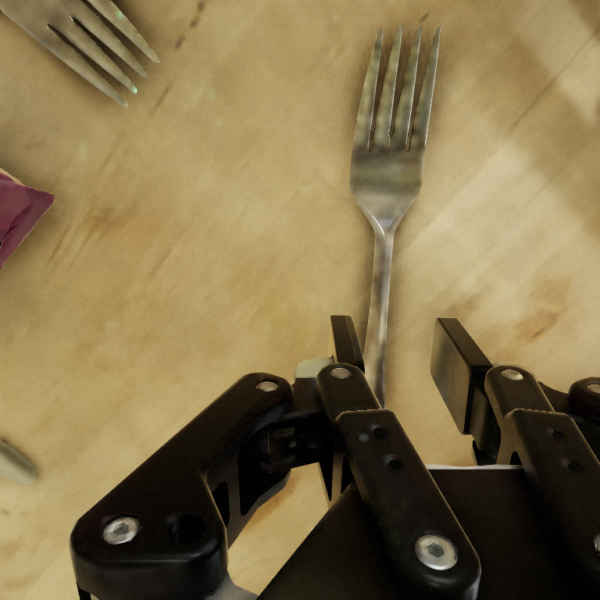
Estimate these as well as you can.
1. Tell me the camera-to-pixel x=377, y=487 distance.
81 millimetres.
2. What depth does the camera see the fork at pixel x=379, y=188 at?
184 millimetres.
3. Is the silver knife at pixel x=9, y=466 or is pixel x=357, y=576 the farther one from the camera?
The silver knife at pixel x=9, y=466.
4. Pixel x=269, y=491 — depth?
118 millimetres.
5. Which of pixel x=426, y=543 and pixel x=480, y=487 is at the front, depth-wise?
Pixel x=426, y=543.
